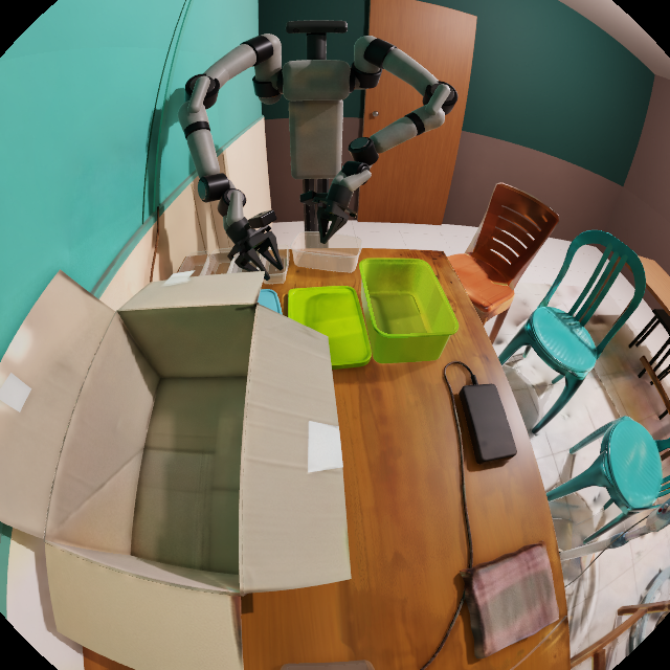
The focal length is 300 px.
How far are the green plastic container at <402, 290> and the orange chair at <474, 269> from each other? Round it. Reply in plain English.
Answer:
88 cm
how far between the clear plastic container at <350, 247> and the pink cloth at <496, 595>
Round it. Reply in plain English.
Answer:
Around 84 cm, point to point.
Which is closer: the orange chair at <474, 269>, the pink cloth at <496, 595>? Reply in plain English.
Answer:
That's the pink cloth.
